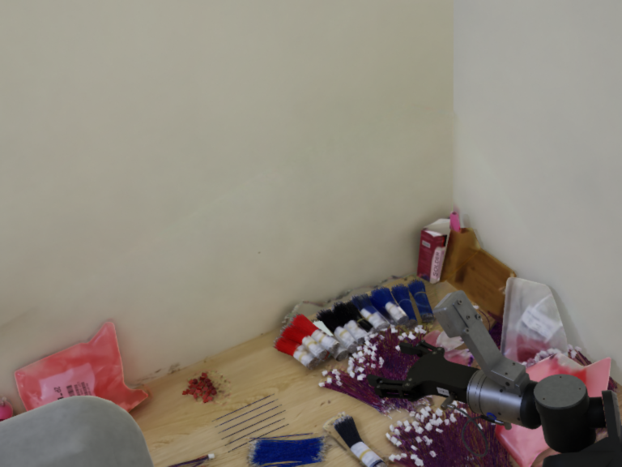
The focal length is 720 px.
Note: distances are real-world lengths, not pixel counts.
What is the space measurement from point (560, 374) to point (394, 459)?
407 mm

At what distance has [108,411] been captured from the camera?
408mm

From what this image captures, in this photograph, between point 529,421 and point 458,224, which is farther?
point 458,224

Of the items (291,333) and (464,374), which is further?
(291,333)

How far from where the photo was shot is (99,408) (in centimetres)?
40.8

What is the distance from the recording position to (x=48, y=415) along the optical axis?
398 millimetres

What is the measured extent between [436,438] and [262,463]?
29.0cm

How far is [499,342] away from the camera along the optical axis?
1355 mm

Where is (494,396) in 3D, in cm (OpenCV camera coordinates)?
(22.5, 19.9, 87.9)

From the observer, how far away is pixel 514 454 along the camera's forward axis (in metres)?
1.128

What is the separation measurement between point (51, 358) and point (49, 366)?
0.042 ft

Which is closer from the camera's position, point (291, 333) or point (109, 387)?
point (109, 387)

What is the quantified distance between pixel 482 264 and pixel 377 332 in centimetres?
26.2

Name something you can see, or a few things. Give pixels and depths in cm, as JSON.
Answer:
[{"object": "blue wire bundles", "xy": [402, 293], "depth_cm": 149.2}, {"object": "brown box", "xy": [468, 242], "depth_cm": 149.6}, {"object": "maroon box", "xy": [428, 267], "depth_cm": 153.8}, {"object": "dark wire bundles", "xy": [364, 302], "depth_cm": 146.2}]

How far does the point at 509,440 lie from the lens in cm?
113.7

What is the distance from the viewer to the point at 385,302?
4.761ft

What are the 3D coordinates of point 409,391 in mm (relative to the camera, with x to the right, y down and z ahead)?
(133, 213, 971)

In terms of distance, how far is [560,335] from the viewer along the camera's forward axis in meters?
1.285
